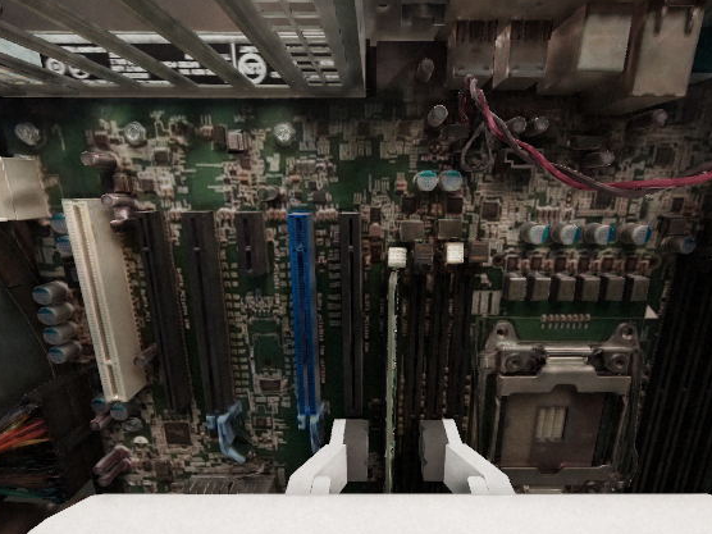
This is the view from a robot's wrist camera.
How much distance separates the camera from the green ram near <395, 306>, in cm?
13.0 centimetres

Is the point at <387, 284> less than 30 centimetres out from the lens?
Yes

What distance separates the point at <624, 44> from the camera, in cm?
10.1 centimetres

How far is the point at <4, 160> from me, looking through this camera, in cm?
13.7 centimetres

Range to the point at <122, 259>, in cm?
15.5 centimetres

depth of the point at <73, 359>
Report lengths in cm.
16.7 centimetres

which of the point at <451, 529> and the point at <655, 346> does the camera see from farther away
The point at <655, 346>

